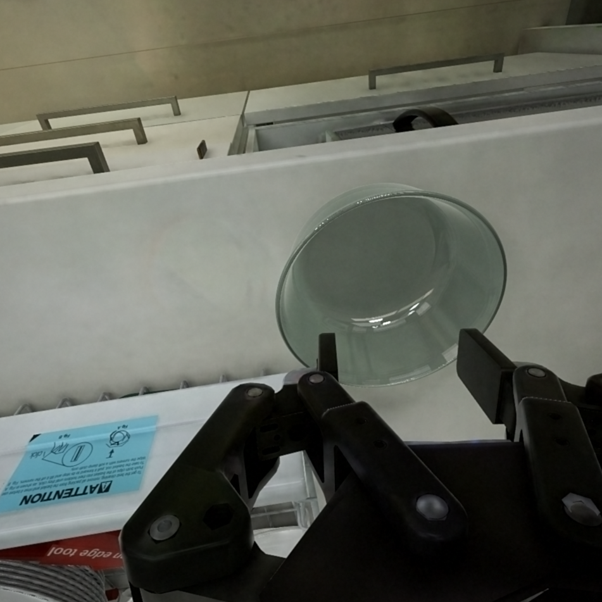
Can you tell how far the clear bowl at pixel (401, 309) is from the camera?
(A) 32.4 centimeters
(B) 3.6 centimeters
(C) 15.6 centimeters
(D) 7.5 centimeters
(A)
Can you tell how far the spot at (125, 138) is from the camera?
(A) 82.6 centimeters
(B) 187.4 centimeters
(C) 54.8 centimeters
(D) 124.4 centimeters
(C)
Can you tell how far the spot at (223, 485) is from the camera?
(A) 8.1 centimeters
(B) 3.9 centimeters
(A)
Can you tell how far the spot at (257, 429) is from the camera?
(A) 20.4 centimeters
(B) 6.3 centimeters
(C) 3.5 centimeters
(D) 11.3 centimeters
(D)
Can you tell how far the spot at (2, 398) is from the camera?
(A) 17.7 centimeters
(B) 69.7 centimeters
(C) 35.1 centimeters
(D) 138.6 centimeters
(C)
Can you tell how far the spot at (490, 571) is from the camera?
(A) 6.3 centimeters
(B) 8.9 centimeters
(A)
